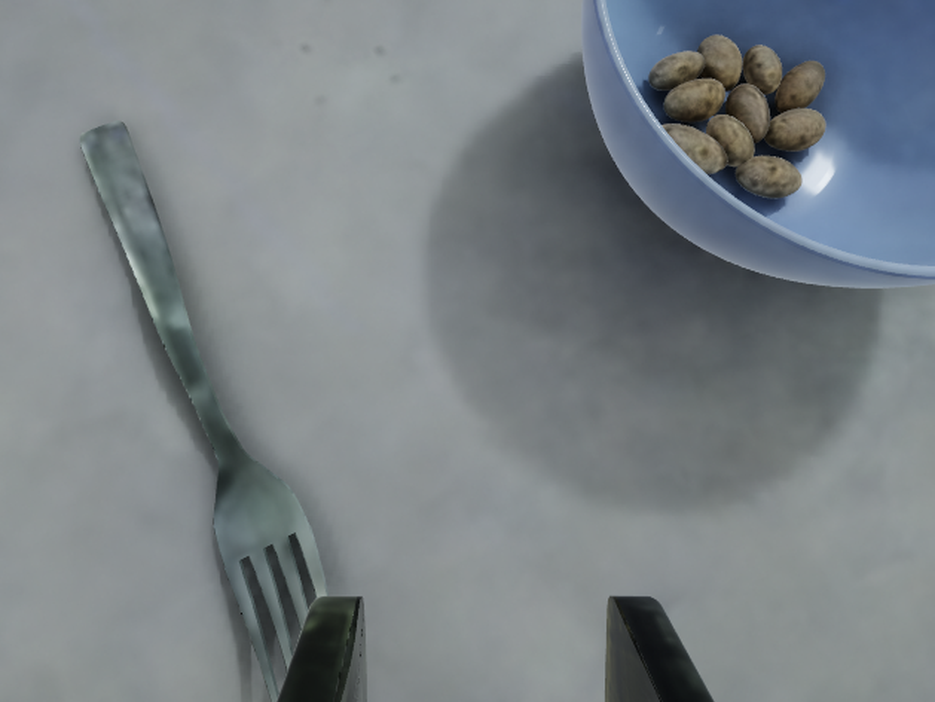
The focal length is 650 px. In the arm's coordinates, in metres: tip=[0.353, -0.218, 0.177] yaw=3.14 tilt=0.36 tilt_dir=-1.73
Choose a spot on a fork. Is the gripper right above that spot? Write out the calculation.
Fork: pixel (269, 515)
Where the gripper would land: (445, 543)
Error right in the picture ≈ -0.053 m
Error up in the picture ≈ 0.009 m
Picture right, in the arm's axes = (cos(yaw), sin(yaw)) = (cos(3.14), sin(3.14)) = (-1.000, 0.002)
Picture up, in the arm's axes = (-sin(yaw), cos(yaw)) = (-0.002, -1.000)
Move = error right · picture right + error up · picture up = -0.053 · (-1.000, 0.002) + 0.009 · (-0.002, -1.000) = (0.053, -0.009) m
Target = tip + move = (0.353, -0.218) + (0.053, -0.009) = (0.406, -0.227) m
Length of the move = √(0.053² + (-0.009)²) = 0.054 m
Lined up (within 0.02 m)? 0.054 ≥ 0.02, so no
